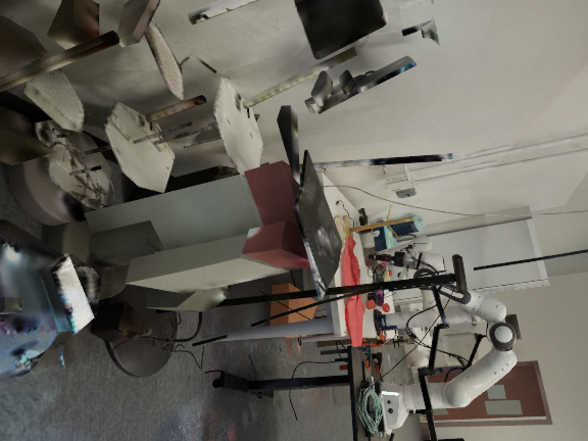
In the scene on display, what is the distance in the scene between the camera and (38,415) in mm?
1349

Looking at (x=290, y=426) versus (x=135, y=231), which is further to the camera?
(x=290, y=426)

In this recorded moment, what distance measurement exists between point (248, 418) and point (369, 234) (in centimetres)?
125.3

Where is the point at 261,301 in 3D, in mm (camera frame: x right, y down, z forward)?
(-126, 317, 1763)

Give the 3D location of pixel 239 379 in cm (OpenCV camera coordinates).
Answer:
(-28.5, 82.8, 235.1)

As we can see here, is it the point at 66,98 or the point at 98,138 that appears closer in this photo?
the point at 66,98

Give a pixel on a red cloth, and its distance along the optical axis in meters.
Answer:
(355, 303), 2.228 meters

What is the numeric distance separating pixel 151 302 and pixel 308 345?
2.285 meters

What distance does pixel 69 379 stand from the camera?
1.479m

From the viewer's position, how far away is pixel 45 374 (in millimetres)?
1398

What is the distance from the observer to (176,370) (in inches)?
79.17

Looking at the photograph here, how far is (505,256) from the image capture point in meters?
3.242

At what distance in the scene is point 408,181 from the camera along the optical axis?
222.1 centimetres

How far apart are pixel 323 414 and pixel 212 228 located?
2.742 meters

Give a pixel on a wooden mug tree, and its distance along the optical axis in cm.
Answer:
(347, 231), 236.9 cm

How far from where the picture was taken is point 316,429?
11.437 feet

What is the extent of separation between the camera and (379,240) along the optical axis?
3135 mm

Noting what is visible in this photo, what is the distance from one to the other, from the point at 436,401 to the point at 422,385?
49.8 cm

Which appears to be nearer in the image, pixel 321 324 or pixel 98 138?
pixel 98 138
